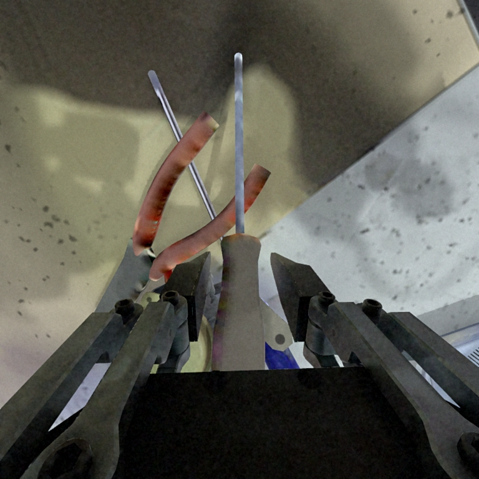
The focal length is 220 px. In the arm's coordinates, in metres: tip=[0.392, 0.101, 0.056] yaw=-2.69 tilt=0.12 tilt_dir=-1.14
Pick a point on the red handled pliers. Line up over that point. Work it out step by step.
Red handled pliers: at (153, 204)
Spot straight below the gripper: (240, 254)
Gap right in the image ~ -0.063 m
Gap up in the image ~ 0.030 m
Image right, in the arm's axes = (cos(yaw), sin(yaw)) = (cos(-2.69), sin(-2.69)) = (-0.900, -0.436)
Image up, in the arm's axes = (-sin(yaw), cos(yaw)) = (0.436, -0.900)
Move = gap right * image right + gap up * image up = -0.063 * (-0.900, -0.436) + 0.030 * (0.436, -0.900) = (0.070, 0.000) m
Target = tip + move = (0.392, 0.101) + (0.070, 0.000) = (0.462, 0.101) m
Length of the move = sqrt(0.070**2 + 0.000**2) = 0.070 m
Already lined up (within 0.02 m)? 0.070 >= 0.02, so no
